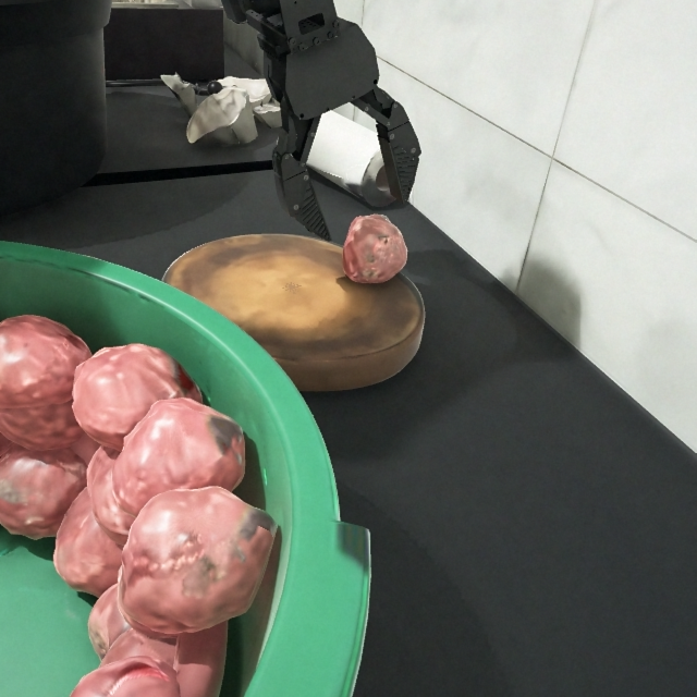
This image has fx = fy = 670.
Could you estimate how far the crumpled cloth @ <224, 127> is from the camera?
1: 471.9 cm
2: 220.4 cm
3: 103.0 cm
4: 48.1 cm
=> 3
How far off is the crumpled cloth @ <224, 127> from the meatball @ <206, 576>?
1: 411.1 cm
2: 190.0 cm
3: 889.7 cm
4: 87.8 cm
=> 4
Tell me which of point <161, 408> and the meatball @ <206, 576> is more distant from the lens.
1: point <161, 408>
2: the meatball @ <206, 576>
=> 1
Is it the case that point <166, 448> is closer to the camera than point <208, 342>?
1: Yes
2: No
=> 1
